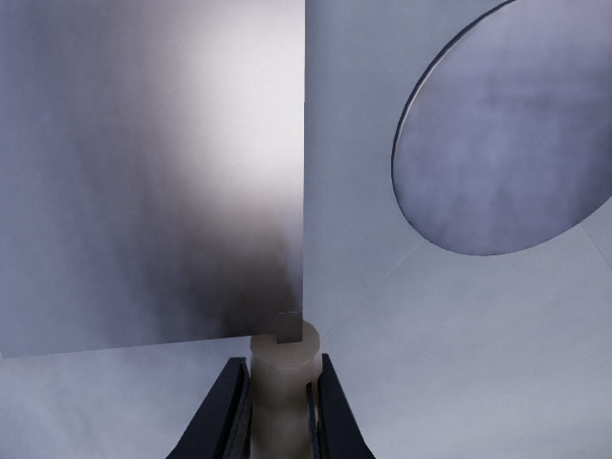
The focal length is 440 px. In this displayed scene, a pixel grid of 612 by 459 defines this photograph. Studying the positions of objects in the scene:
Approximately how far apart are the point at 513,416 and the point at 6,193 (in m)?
0.217

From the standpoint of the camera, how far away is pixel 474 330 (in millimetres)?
167

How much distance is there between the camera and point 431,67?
0.107 metres

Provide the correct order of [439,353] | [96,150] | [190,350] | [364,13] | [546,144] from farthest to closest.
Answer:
[439,353] > [190,350] > [546,144] > [364,13] > [96,150]

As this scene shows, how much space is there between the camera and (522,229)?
0.464 ft

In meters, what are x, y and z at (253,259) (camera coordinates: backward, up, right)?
(-0.089, -0.006, -0.011)

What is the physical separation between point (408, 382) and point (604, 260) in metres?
0.086

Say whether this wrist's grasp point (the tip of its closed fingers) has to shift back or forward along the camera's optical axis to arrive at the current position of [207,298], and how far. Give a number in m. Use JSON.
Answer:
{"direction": "back", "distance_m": 0.025}

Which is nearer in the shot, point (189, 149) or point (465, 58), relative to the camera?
point (189, 149)

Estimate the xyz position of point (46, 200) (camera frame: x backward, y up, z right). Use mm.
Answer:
(-77, 5, -45)

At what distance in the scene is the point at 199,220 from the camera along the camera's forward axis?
0.083 m

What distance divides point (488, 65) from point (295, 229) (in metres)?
0.066

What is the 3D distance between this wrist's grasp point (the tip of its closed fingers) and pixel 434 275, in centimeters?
6.4

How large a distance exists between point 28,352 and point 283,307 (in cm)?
5.5

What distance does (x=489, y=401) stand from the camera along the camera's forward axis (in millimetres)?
194

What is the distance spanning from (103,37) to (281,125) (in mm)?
30

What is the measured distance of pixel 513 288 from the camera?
0.158m

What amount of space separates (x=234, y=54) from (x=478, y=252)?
107mm

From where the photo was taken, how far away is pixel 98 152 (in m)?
0.074

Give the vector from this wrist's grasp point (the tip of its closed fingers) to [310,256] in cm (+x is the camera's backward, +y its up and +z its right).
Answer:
(-1.8, 3.2, 0.7)

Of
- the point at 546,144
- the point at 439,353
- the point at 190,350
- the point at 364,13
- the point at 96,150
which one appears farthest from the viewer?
the point at 439,353

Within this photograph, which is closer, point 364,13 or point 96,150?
point 96,150

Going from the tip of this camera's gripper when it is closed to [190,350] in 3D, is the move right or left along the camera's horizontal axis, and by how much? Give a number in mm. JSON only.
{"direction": "left", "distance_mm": 33}

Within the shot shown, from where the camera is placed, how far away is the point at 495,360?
7.04 inches

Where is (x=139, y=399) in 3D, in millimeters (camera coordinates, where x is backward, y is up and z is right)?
(-157, -61, -60)

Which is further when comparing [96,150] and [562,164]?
[562,164]

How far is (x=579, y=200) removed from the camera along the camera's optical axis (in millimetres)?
138
